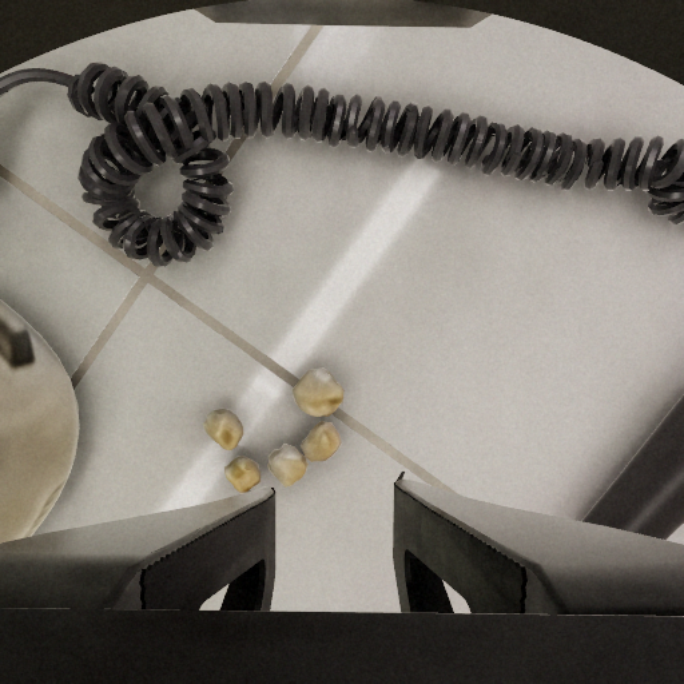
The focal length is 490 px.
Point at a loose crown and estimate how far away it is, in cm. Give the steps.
Location: (225, 422)
Opposite edges: (209, 412), (239, 442)
Span in the image = √((239 − 209)² + (442 − 412)²) = 42 px
Real span ≈ 1.4 cm
Depth = focal length × real span ÷ span in the image = 490 × 1.4 ÷ 42 = 16.3 cm
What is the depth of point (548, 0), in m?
0.015
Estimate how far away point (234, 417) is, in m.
0.164
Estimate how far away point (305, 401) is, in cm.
16.1
